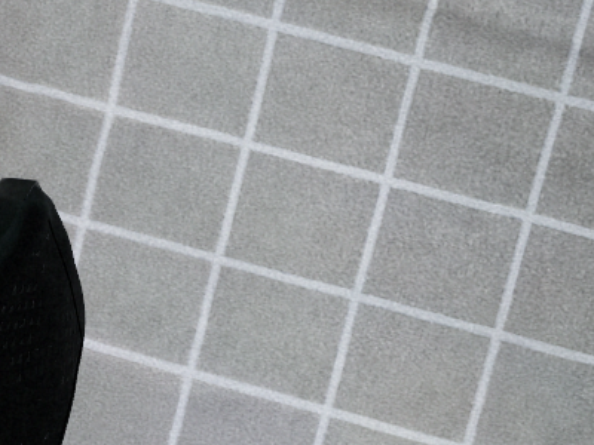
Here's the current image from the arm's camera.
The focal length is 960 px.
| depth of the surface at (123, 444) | 32.8 centimeters |
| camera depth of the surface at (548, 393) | 30.6 centimeters |
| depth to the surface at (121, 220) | 32.5 centimeters |
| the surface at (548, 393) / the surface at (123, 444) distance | 14.3 centimeters |
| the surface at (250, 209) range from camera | 31.8 centimeters |
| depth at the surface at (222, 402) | 32.2 centimeters |
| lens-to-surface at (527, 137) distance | 30.2 centimeters |
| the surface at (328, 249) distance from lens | 31.5 centimeters |
